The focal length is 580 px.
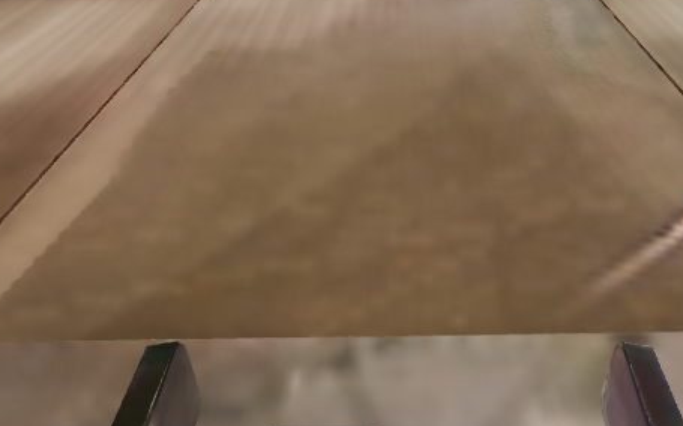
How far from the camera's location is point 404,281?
33.9 cm

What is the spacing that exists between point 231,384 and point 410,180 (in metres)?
0.249

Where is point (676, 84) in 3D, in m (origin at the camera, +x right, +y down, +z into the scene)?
(0.309, -0.118, 0.494)

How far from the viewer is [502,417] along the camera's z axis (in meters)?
0.170

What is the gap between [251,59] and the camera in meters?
0.589

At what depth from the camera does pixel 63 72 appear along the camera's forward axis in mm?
589

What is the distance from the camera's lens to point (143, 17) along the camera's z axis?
0.702 metres

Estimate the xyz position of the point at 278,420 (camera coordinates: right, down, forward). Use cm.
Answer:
(-1.6, 5.6, 17.7)

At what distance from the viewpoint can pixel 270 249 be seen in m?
0.369

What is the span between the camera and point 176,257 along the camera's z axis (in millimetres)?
372

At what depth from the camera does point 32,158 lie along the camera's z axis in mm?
470

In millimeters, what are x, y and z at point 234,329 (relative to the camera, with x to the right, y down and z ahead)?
(-52, 57, 325)

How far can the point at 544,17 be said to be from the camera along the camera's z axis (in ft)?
2.079
